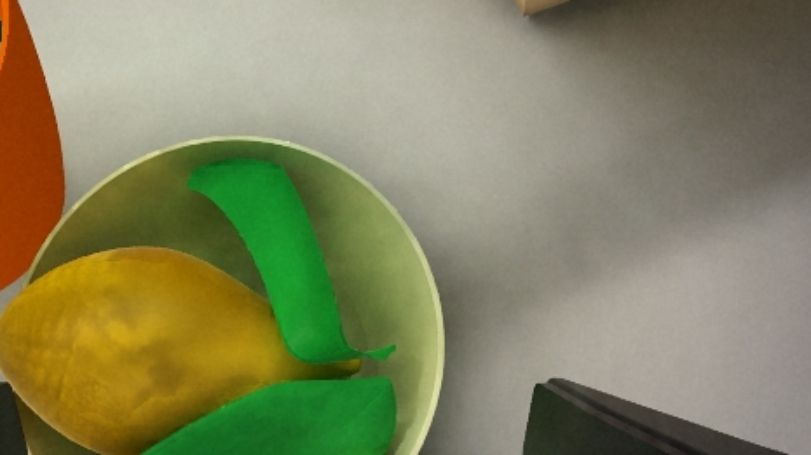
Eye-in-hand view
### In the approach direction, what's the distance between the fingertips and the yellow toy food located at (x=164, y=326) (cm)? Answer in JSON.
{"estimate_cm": 5.3}

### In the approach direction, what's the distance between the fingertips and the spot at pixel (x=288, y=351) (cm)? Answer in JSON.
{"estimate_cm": 5.4}

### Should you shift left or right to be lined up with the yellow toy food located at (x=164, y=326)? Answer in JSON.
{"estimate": "left"}

